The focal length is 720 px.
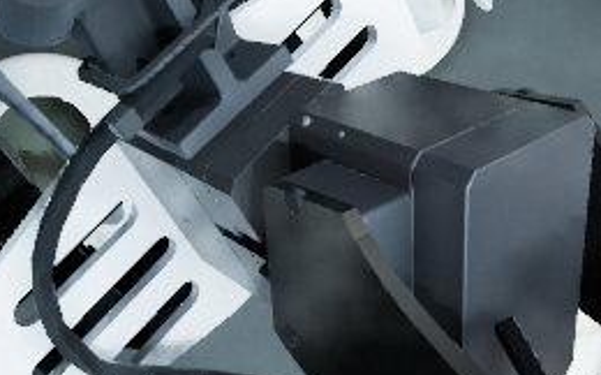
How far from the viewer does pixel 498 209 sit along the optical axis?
10.5 cm

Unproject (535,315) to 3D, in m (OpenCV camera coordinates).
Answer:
(0.034, 0.019, 0.121)

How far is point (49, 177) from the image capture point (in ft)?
1.295

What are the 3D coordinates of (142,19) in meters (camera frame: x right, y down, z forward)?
(-0.028, -0.030, 0.122)

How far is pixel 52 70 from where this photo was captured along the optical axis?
1.133ft

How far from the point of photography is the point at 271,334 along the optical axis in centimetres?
43.1

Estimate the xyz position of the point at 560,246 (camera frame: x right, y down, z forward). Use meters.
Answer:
(0.038, 0.008, 0.120)

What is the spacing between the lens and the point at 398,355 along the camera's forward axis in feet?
0.329

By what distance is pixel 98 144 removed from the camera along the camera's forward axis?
12.1 cm

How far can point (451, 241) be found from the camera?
0.104 m

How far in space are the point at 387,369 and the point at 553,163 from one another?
0.123ft

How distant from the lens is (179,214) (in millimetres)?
158

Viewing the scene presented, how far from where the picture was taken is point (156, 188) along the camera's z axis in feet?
0.511
